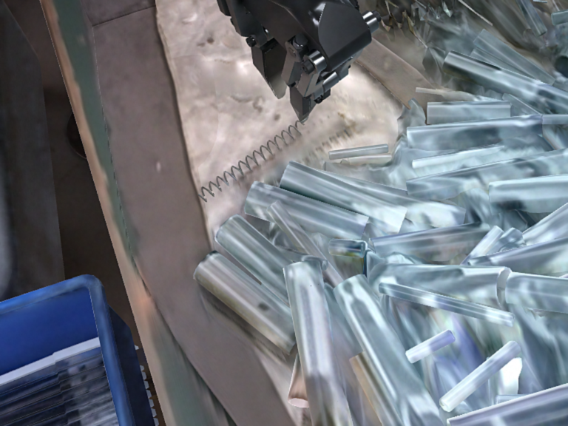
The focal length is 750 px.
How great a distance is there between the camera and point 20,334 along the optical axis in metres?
0.681

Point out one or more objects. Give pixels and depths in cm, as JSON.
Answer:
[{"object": "grey tube", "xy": [277, 315], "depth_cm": 41.4}]

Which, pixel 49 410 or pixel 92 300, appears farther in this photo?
pixel 49 410

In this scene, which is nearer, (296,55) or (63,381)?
(296,55)

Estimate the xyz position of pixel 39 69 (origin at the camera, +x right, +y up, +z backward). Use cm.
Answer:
(-34.9, 20.4, -107.4)

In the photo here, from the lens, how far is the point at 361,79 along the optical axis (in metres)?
0.494

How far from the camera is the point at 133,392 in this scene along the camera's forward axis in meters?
0.672

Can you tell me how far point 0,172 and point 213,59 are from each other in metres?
0.420

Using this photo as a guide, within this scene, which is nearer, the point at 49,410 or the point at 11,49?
the point at 49,410

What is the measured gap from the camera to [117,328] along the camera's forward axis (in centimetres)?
69.1

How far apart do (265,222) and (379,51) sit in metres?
0.141

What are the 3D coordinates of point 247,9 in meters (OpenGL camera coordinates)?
(-0.018, 0.101, -0.373)

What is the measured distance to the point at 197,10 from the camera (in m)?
0.511

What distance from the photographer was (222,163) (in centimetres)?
47.0

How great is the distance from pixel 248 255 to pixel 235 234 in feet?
0.046

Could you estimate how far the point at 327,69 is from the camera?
0.336 metres

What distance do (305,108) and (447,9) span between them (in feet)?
0.478

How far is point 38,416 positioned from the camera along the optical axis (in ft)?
2.289
